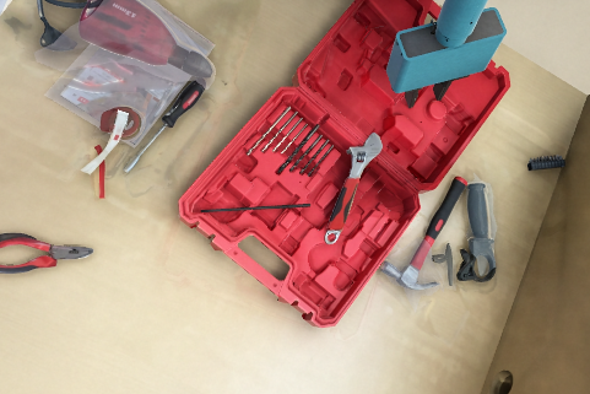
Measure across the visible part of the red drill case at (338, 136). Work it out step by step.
True size ~ 29.2 cm
Endpoints: (278, 89), (419, 201)
Apparent size = sqrt((419 - 278)**2 + (201 - 89)**2) = 180 px
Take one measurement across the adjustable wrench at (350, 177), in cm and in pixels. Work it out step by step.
True size ~ 16.8 cm
Endpoints: (327, 226), (372, 132)
Apparent size = sqrt((372 - 327)**2 + (226 - 132)**2) = 104 px
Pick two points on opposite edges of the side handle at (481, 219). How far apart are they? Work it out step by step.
True size ~ 17.2 cm
Endpoints: (475, 280), (486, 182)
Apparent size = sqrt((486 - 475)**2 + (280 - 182)**2) = 99 px
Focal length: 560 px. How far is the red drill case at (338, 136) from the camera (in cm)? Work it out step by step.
Distance = focal length * true size / apparent size = 560 * 29.2 / 180 = 90.8 cm
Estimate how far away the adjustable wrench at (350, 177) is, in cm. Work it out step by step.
Distance = focal length * true size / apparent size = 560 * 16.8 / 104 = 90.5 cm
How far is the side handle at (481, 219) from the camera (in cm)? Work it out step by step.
Distance = focal length * true size / apparent size = 560 * 17.2 / 99 = 97.3 cm
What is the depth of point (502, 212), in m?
1.012
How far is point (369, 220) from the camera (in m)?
0.924
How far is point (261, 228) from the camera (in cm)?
88.8
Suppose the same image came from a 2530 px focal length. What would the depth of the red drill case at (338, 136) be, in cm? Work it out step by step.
Distance = focal length * true size / apparent size = 2530 * 29.2 / 180 = 410.4 cm
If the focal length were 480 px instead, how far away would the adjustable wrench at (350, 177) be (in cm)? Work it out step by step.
Distance = focal length * true size / apparent size = 480 * 16.8 / 104 = 77.5 cm
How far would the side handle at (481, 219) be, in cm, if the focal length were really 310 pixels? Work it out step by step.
Distance = focal length * true size / apparent size = 310 * 17.2 / 99 = 53.9 cm
